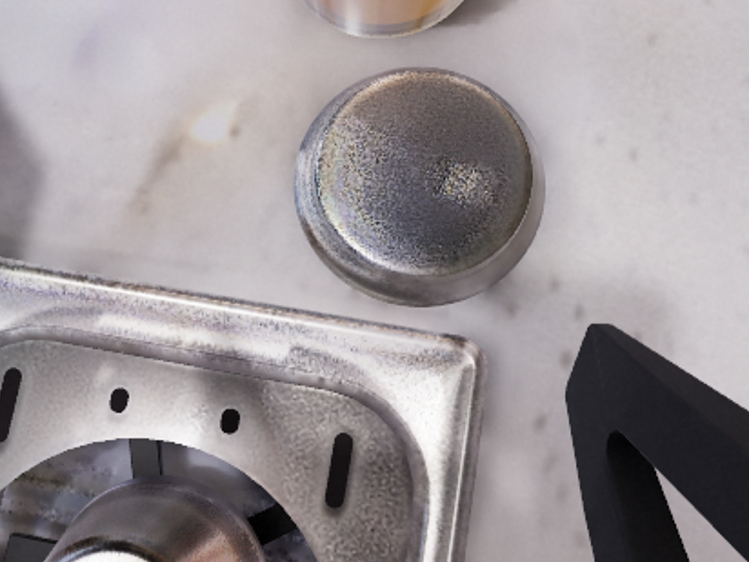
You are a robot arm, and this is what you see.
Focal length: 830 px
(1) lateral offset of the round steel lid from the gripper fingers (centimetres)? Round it.
Solution: Right 4 centimetres.
(2) left or right for pixel 704,53
Solution: Right.
(3) camera to the round steel lid distance pls
I need it in centimetres. Round it.
Solution: 22 centimetres.
